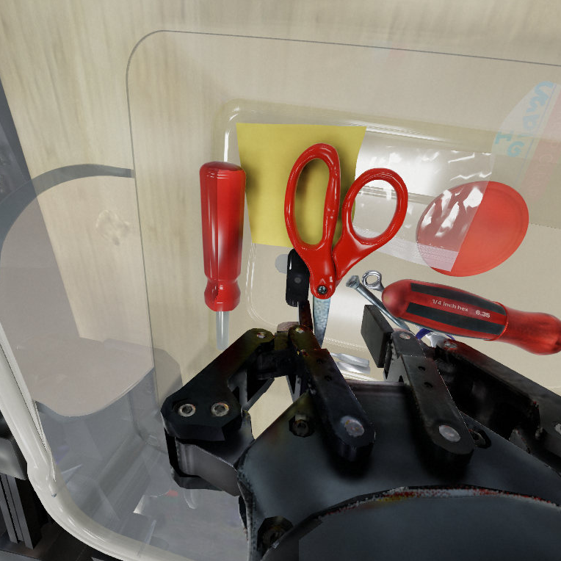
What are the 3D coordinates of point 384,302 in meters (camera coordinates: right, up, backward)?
(0.069, -0.014, -0.169)

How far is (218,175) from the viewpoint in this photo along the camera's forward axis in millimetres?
148

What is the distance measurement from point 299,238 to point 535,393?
0.431 feet

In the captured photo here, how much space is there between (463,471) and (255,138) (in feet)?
0.57

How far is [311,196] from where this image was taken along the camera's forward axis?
0.538 feet

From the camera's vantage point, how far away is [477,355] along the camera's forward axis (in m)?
0.11

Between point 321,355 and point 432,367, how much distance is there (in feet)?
0.13

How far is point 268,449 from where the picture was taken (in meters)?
0.07

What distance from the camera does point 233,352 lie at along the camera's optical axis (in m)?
0.10

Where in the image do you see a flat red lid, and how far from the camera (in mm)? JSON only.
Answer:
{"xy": [505, 233], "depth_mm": 155}

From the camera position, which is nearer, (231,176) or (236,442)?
(236,442)

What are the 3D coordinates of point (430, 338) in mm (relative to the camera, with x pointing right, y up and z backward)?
(117, -45, -200)

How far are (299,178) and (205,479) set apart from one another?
0.15 metres

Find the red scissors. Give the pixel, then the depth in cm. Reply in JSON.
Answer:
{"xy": [336, 264], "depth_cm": 17.0}

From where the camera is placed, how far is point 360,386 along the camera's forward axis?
0.09 meters

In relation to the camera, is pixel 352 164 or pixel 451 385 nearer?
pixel 451 385

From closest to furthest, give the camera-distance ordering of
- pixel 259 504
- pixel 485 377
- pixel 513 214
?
pixel 259 504 → pixel 485 377 → pixel 513 214

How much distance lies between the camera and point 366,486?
61mm

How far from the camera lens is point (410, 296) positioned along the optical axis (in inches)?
6.23
